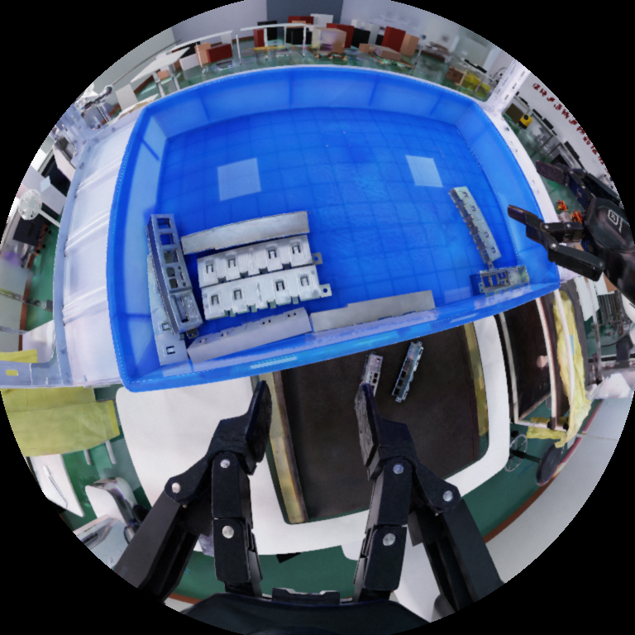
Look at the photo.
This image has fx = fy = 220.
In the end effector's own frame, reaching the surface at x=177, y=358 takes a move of 5.3 in left, 1.3 in down and 2.5 in forward.
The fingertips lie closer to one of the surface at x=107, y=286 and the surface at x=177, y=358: the surface at x=177, y=358.
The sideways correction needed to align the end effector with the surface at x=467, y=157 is 10.3 in right.
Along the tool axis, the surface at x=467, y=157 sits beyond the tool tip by 10.5 in.
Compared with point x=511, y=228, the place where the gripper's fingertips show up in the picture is lower.
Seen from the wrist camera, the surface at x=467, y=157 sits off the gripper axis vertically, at 8.7 in up.
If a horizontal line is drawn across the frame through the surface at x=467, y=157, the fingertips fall below it.
